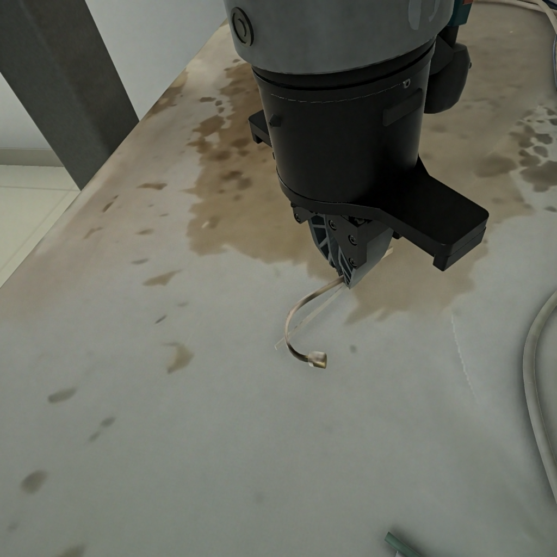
- For the surface at (x=108, y=154) and the surface at (x=383, y=253), which is farther from the camera? Answer in a sentence.
- Of the surface at (x=108, y=154) and the surface at (x=383, y=253), the one sitting further away is the surface at (x=108, y=154).
- What's the 3D distance the surface at (x=72, y=119) to the grey cable at pixel (x=528, y=363) (inches)? Answer in a sentence.
- The actual distance between the surface at (x=72, y=119) and the grey cable at pixel (x=528, y=363) is close to 24.1 inches.
- What's the 3D distance the surface at (x=317, y=16) to the surface at (x=30, y=68) (inches)? Answer in a sentence.
- The vector from the surface at (x=317, y=16) to the surface at (x=30, y=68) has a length of 21.7 inches.
- distance camera the grey cable at pixel (x=528, y=363)
[inches] Answer in a sentence.
- The camera is separated from the grey cable at pixel (x=528, y=363) by 9.5 inches.
- How far away does the surface at (x=13, y=222) sit from the point where this was shot (inches)? Answer in a sentence.
- The depth of the surface at (x=13, y=222) is 65.2 inches.
- Do you think the surface at (x=357, y=22) or the surface at (x=72, y=119) is closer to the camera? Answer in a sentence.
- Of the surface at (x=72, y=119) and the surface at (x=357, y=22), the one nearer the lens is the surface at (x=357, y=22).
- Is the surface at (x=30, y=68) at less than 10 inches from the camera? (Y/N)
- N.
- How far away does the surface at (x=317, y=16) sit from the point where this was shot (inches)? Answer in a sentence.
- The surface at (x=317, y=16) lies at roughly 4.2 inches from the camera.
